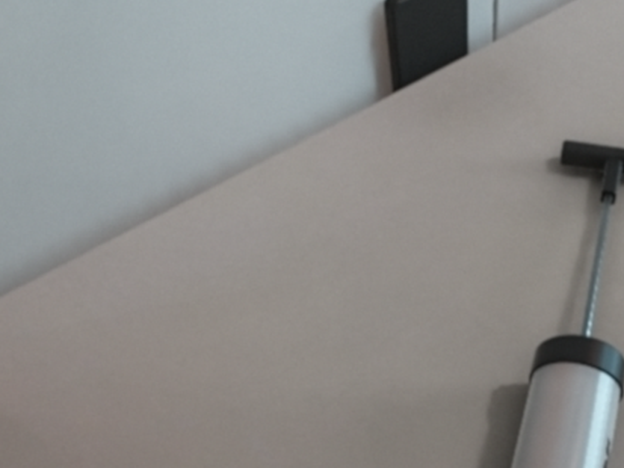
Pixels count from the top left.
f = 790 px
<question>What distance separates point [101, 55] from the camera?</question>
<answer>The depth is 38.4 centimetres.</answer>
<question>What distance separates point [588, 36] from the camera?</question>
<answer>The depth is 47.0 centimetres.</answer>
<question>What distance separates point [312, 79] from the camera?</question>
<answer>The depth is 45.2 centimetres.</answer>
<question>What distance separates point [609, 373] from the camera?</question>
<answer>The depth is 27.6 centimetres.</answer>
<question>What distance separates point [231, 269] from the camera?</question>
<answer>The depth is 38.8 centimetres.</answer>
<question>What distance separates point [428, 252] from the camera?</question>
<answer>The depth is 37.6 centimetres.</answer>
